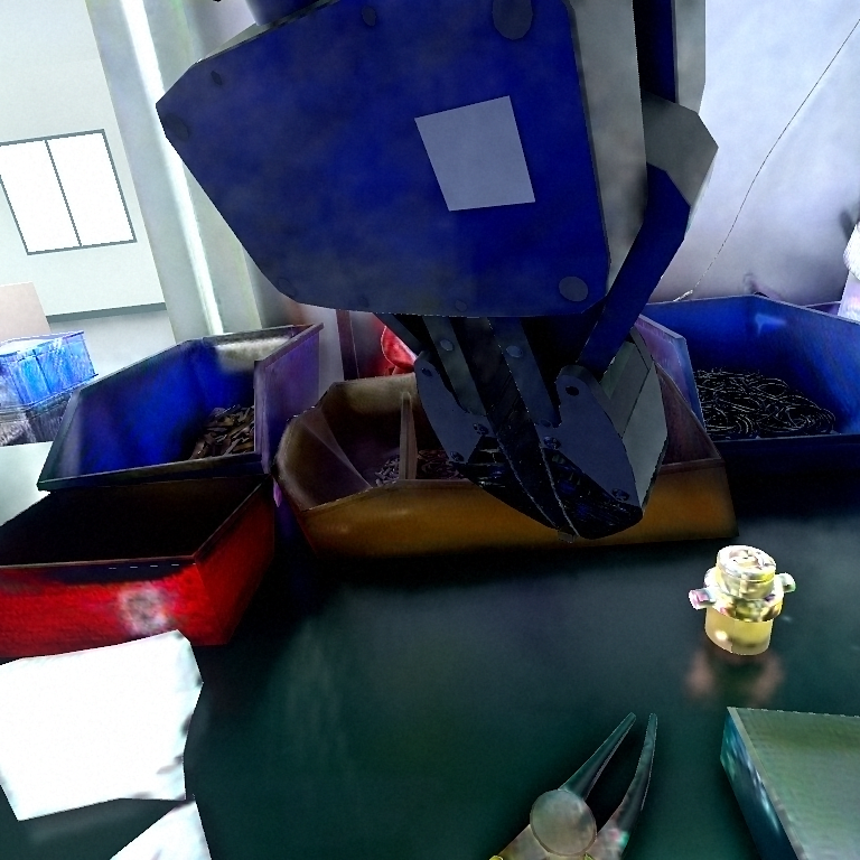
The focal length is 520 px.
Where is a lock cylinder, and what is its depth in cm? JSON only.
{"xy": [737, 622], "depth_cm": 19.7}
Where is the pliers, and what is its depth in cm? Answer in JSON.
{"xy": [555, 830], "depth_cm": 14.5}
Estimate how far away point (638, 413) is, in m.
0.130
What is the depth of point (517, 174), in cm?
6.7
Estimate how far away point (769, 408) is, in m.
0.381
